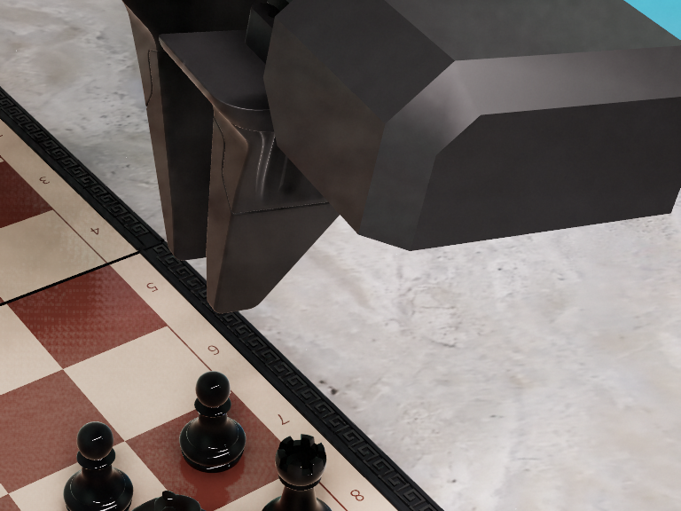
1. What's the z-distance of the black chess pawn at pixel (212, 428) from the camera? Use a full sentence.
The z-distance from the camera to the black chess pawn at pixel (212, 428) is 13.7 in.
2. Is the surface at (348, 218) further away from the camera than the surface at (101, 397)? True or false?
false
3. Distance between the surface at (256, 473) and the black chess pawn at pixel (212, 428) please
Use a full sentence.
In the real scene, the surface at (256, 473) and the black chess pawn at pixel (212, 428) are separated by 0.6 in, point to point.
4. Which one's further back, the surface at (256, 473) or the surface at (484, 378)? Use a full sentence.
Checking the surface at (256, 473) against the surface at (484, 378), the farther from the camera turns out to be the surface at (484, 378).
